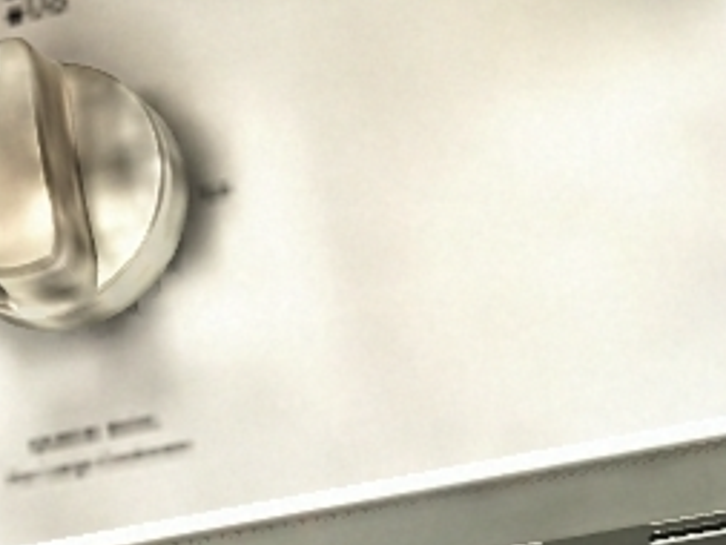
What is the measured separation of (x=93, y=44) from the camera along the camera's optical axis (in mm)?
287

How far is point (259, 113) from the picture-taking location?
0.279 m

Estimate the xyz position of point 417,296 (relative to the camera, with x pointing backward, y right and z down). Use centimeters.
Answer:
(-26.6, 1.0, 0.4)

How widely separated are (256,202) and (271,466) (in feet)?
0.165

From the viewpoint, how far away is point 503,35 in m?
0.277

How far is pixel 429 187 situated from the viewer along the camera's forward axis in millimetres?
271

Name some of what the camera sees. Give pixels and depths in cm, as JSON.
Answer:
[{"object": "stove knob", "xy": [41, 179], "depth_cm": 24.0}]

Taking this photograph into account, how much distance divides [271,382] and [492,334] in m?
0.041

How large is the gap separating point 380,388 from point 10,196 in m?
0.075

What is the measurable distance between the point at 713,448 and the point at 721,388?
0.010 metres

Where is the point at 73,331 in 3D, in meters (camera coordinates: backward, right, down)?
(-0.273, -0.056, 0.011)

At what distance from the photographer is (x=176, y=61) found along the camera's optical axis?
28.4 centimetres

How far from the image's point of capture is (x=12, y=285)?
24.6 centimetres

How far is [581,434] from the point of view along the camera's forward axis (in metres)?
0.257

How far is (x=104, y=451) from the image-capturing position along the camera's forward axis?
266 millimetres
